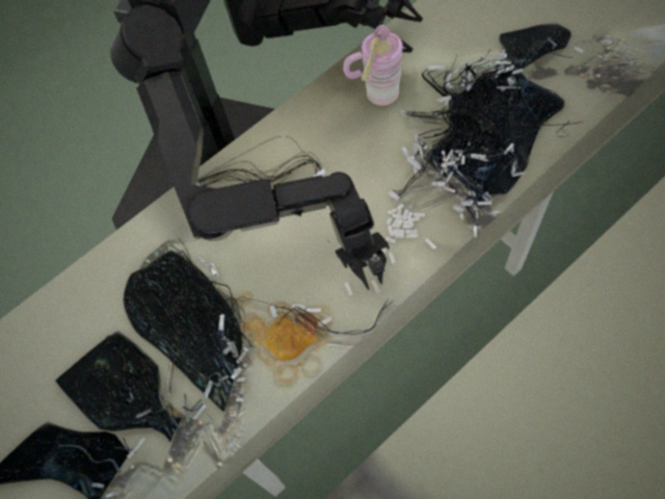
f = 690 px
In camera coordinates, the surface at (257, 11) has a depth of 1.80 metres.
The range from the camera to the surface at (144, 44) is 1.31 metres.
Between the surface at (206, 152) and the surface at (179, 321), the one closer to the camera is the surface at (179, 321).
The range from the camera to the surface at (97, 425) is 1.37 metres.
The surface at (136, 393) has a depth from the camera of 1.40 metres.
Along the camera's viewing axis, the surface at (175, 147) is 1.33 metres out.
